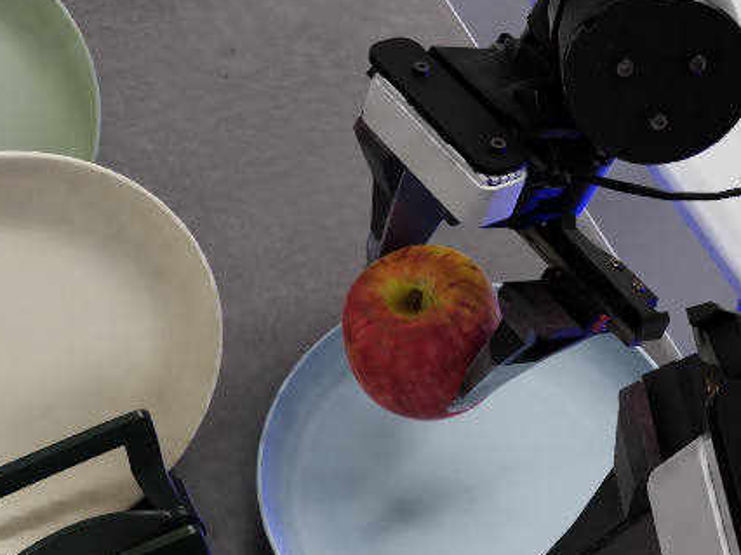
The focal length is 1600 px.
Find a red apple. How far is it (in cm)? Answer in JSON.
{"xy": [432, 338], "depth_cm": 64.4}
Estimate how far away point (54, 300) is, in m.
0.69
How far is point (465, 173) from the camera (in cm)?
54.8
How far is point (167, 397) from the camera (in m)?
0.73
